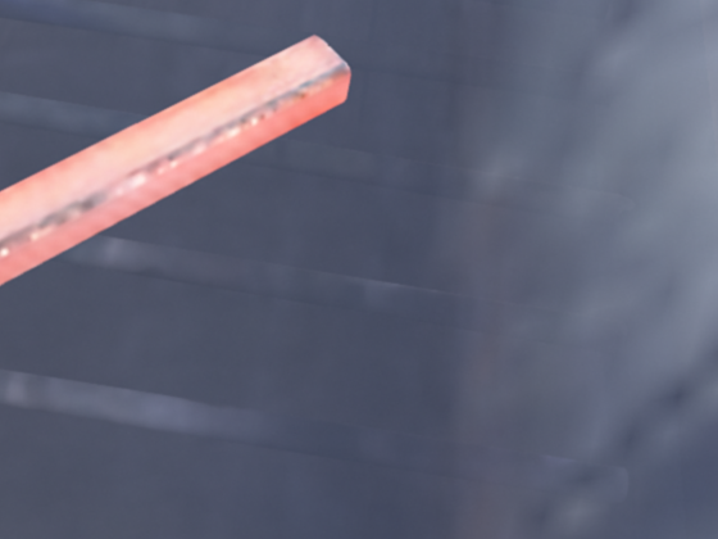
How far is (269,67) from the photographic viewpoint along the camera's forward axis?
0.137m

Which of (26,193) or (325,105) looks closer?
(26,193)

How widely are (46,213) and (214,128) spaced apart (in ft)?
0.081

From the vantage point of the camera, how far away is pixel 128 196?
12.5cm

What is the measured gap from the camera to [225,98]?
0.133 meters

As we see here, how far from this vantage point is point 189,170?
13.0 cm

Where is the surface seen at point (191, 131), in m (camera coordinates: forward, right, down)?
(0.129, -0.022, -0.018)

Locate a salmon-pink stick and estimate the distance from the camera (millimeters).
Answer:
(33, 230), 118 millimeters

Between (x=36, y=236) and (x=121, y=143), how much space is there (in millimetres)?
17

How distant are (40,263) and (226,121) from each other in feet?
0.099

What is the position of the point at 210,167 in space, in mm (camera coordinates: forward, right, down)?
(133, -20, -14)

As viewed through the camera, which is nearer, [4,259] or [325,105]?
[4,259]

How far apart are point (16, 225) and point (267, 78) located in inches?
1.56

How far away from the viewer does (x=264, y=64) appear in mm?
137

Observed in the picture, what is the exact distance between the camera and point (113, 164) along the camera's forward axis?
0.125 metres

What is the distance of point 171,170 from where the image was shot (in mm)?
127

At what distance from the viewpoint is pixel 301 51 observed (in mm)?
139
